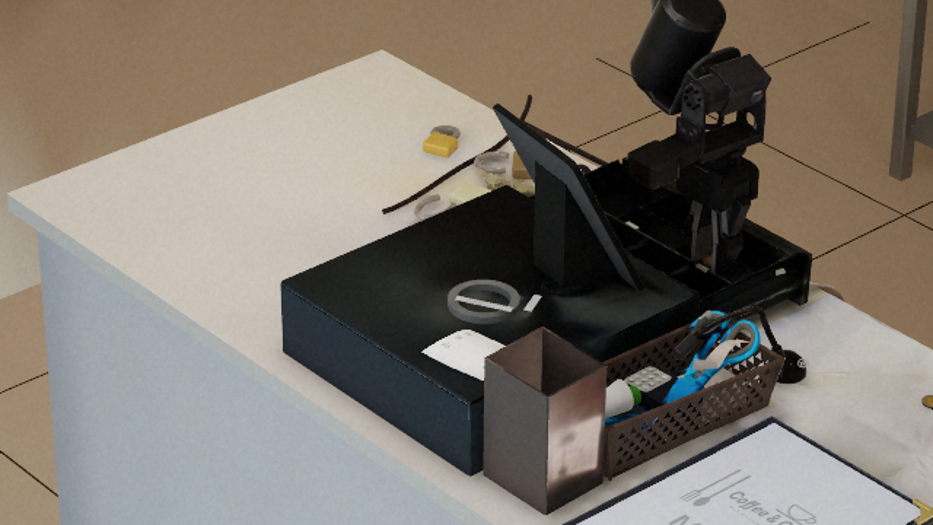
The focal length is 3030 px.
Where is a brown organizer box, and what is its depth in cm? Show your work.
Pixel: (559, 425)
Edges: (543, 514), (545, 328)
Apparent size = sqrt((545 - 543)^2 + (514 - 328)^2) = 186 px
Actual size: about 19.8 cm
Distance = focal length * actual size / apparent size = 3030 * 19.8 / 186 = 322.5 cm
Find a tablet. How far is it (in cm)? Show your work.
Pixel: (567, 215)
Edges: (495, 103), (593, 282)
Apparent size = sqrt((593 - 495)^2 + (282 - 103)^2) = 204 px
Actual size: about 23.2 cm
Distance = focal length * actual size / apparent size = 3030 * 23.2 / 204 = 344.6 cm
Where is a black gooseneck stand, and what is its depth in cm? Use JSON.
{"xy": [790, 374], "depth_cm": 338.6}
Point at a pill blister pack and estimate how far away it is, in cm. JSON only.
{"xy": [642, 379], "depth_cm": 330.8}
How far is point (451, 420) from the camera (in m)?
3.23
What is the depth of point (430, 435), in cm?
326.8
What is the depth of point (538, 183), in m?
3.37
